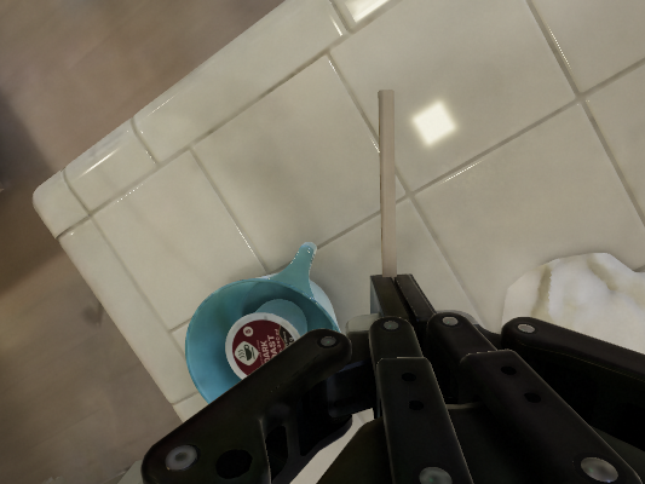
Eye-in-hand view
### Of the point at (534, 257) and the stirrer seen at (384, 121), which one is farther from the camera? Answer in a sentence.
Of the stirrer seen at (384, 121) and the point at (534, 257), the one farther from the camera is the point at (534, 257).

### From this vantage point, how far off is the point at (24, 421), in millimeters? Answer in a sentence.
The point at (24, 421) has a depth from the camera of 1586 mm.

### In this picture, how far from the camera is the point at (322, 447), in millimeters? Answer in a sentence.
Measured from the camera, the point at (322, 447) is 114 mm away.

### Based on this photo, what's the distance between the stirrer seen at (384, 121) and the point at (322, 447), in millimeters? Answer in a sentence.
The 3D distance between the stirrer seen at (384, 121) and the point at (322, 447) comes to 102 mm.

